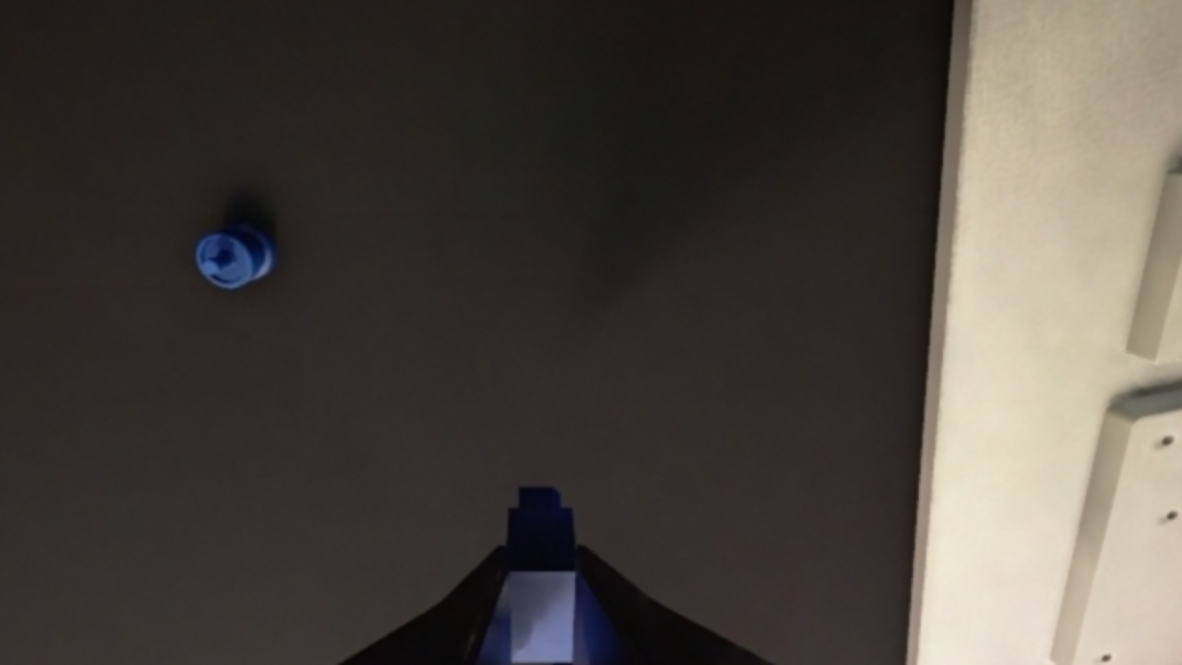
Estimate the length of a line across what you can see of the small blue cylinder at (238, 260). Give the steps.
Physical size ≈ 1.3 cm
Opposite edges: (222, 228), (248, 279)
Size in pixels = √((248 - 222)² + (279 - 228)²) = 57 px
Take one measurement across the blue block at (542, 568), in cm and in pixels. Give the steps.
Physical size ≈ 3.1 cm
Opposite edges: (542, 487), (542, 662)
Size in pixels = 662 - 487 = 175 px
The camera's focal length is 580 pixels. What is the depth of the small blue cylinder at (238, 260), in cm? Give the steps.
Depth = focal length × physical size / size in pixels = 580 × 1.3 / 57 = 13.2 cm
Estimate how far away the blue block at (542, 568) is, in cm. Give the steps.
Depth = focal length × physical size / size in pixels = 580 × 3.1 / 175 = 10.3 cm
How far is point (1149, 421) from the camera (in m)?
0.164
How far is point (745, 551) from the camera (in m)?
0.200
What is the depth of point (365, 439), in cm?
17.7
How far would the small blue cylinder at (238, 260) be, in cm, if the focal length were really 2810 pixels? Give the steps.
Depth = focal length × physical size / size in pixels = 2810 × 1.3 / 57 = 64.1 cm
